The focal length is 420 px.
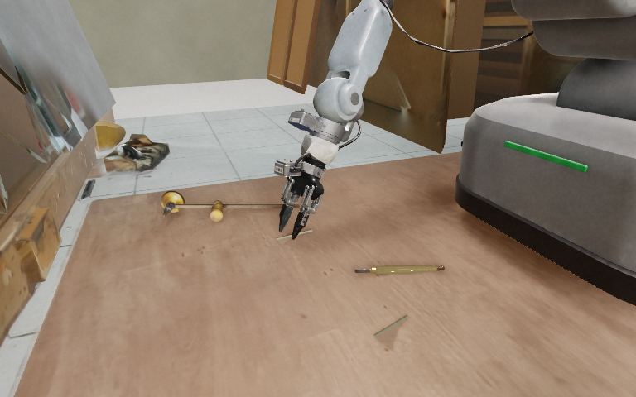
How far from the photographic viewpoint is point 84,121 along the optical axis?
138.4 cm

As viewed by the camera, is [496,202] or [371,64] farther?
[371,64]

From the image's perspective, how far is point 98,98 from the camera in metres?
1.663

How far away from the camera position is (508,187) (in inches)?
29.17

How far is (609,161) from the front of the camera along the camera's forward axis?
0.568m

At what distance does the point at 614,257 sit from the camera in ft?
1.888

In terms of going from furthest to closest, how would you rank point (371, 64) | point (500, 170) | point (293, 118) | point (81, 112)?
point (81, 112), point (371, 64), point (293, 118), point (500, 170)

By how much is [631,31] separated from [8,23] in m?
1.326

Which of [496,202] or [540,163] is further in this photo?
[496,202]

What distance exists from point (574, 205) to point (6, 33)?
1290mm

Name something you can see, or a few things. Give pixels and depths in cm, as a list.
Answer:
- grey pane [43, 59]: 121.5 cm
- small clear glass triangle [385, 333]: 60.1 cm

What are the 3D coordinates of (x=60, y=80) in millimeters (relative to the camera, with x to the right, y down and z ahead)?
(-802, -367, 1293)

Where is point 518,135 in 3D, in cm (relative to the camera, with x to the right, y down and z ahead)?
(34.4, -10.8, 71.2)

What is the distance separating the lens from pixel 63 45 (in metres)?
1.456

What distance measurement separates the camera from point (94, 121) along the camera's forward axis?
4.951 feet

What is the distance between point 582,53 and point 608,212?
25.4cm

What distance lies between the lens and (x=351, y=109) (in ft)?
2.750

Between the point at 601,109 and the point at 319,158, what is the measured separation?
1.609 feet
